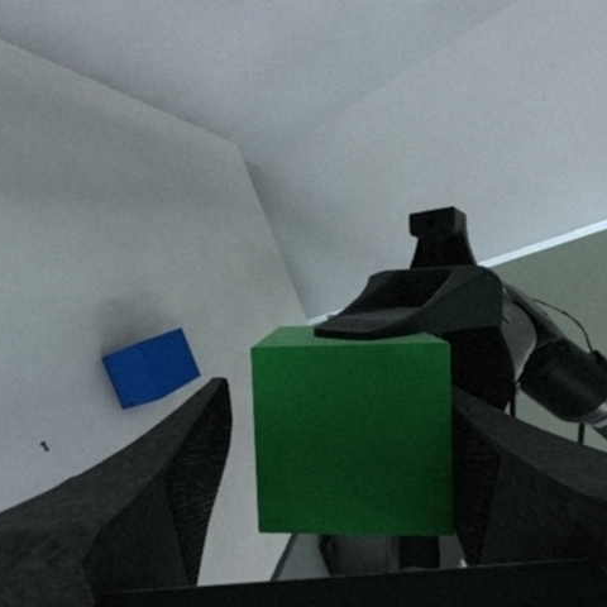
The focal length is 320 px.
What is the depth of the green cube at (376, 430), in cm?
8.0
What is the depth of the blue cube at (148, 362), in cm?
25.7
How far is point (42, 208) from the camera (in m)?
0.270
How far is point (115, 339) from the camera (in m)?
0.289
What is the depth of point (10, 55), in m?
0.288
